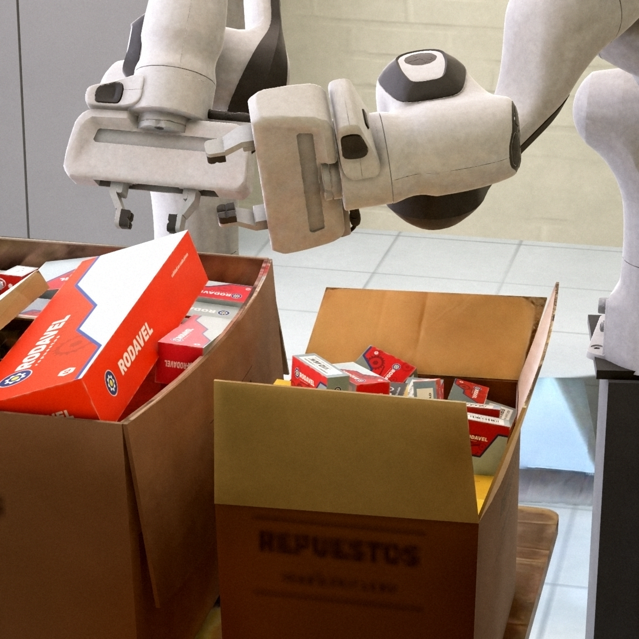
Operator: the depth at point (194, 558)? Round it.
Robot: From where the picture was taken, point (194, 558) is about 2.0 metres away.
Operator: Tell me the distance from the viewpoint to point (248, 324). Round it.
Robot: Seen from the camera, point (248, 324) lies at a depth of 2.1 metres.
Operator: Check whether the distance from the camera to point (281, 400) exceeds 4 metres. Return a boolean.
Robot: False
